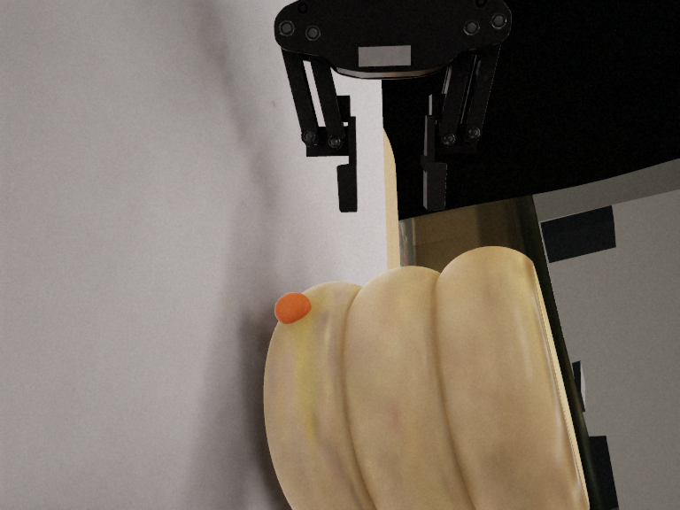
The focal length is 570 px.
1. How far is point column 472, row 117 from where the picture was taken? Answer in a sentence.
It's roughly 229 millimeters from the lens.
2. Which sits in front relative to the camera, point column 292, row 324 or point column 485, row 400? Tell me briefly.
Point column 485, row 400, it seems.
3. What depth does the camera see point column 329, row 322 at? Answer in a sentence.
It's about 202 millimeters away.
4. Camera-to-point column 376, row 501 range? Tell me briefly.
Approximately 187 millimeters.
